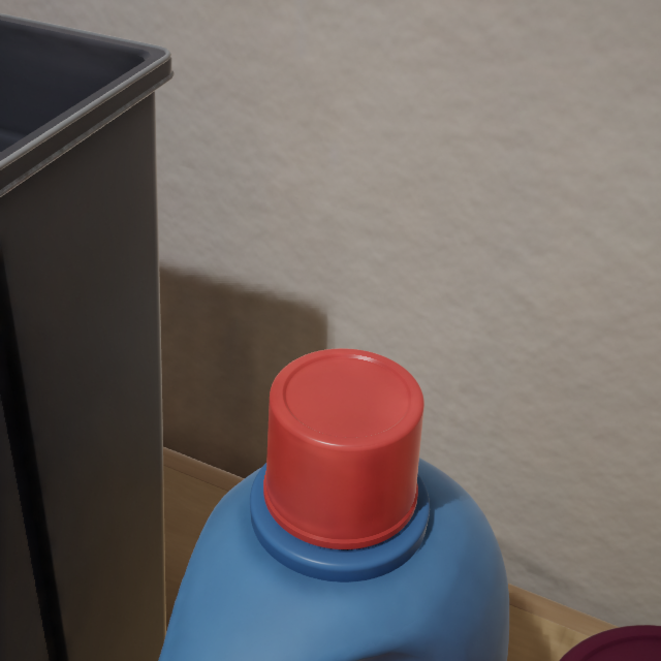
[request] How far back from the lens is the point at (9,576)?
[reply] About 36.9 cm.
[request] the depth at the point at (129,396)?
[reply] That's 42.2 cm.
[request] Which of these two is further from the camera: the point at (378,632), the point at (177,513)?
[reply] My answer is the point at (177,513).
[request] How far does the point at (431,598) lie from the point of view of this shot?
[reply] About 31.0 cm from the camera.
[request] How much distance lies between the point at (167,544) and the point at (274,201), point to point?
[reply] ~23.8 cm
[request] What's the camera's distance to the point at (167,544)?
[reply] About 63.1 cm from the camera.
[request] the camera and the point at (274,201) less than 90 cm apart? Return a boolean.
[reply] true
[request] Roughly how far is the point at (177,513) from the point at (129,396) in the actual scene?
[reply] About 25.1 cm apart.
